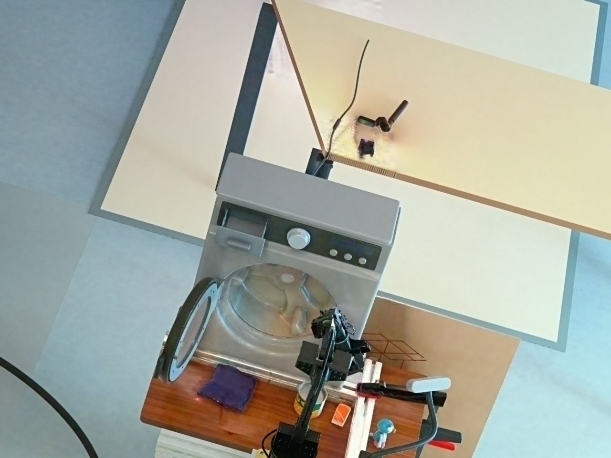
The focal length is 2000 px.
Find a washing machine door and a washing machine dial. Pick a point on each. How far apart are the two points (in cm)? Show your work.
Washing machine door: at (181, 337), depth ≈ 415.3 cm
Washing machine dial: at (296, 241), depth ≈ 422.5 cm
Gap across the image ≈ 31.1 cm
Depth gap = 422.5 − 415.3 = 7.2 cm
Distance = √(gap across the image² + depth gap²) = √(31.1² + 7.2²) = 31.9 cm
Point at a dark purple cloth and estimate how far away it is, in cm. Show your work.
Pixel: (234, 389)
Opposite edges: (211, 378), (251, 398)
Apparent size = √((251 − 211)² + (398 − 378)²) = 45 px
Physical size ≈ 9.8 cm
Distance = focal length × physical size / apparent size = 2000 × 9.8 / 45 = 435.6 cm
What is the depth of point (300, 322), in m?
4.474
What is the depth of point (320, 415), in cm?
447.1
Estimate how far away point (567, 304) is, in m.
6.029
